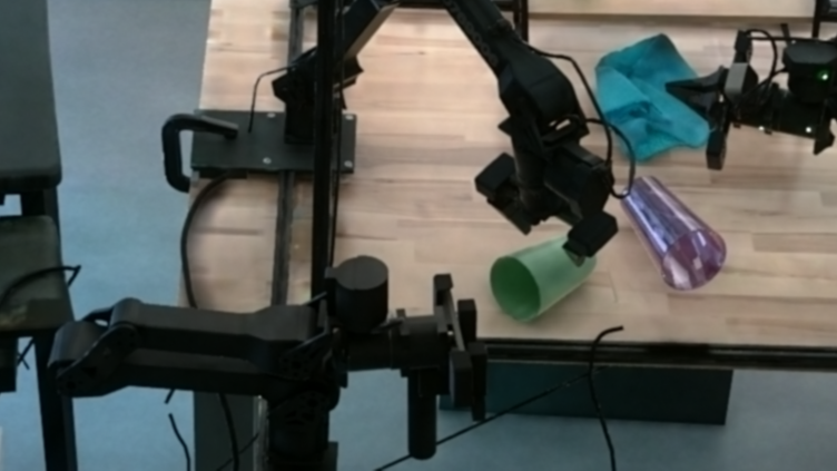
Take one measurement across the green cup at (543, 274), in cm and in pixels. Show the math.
Actual span ≈ 7.5 cm
Opposite edges: (524, 248), (560, 298)
Span in pixels = √((560 − 524)² + (298 − 248)²) = 62 px
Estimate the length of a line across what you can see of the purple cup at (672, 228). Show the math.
Actual span ≈ 7.8 cm
Opposite edges: (649, 254), (691, 209)
Span in pixels = √((691 − 649)² + (254 − 209)²) = 62 px
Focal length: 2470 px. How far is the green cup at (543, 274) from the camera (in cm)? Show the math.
Distance from the camera = focal length × actual span ÷ span in pixels = 2470 × 7.5 ÷ 62 = 298.8 cm
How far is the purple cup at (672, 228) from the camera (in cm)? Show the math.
Distance from the camera = focal length × actual span ÷ span in pixels = 2470 × 7.8 ÷ 62 = 310.7 cm
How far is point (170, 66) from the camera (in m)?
4.830
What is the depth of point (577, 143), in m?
2.847
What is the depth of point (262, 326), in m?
2.646
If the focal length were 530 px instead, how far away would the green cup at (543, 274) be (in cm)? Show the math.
Distance from the camera = focal length × actual span ÷ span in pixels = 530 × 7.5 ÷ 62 = 64.1 cm
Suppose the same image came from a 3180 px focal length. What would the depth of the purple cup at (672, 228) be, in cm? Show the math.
Distance from the camera = focal length × actual span ÷ span in pixels = 3180 × 7.8 ÷ 62 = 400.1 cm
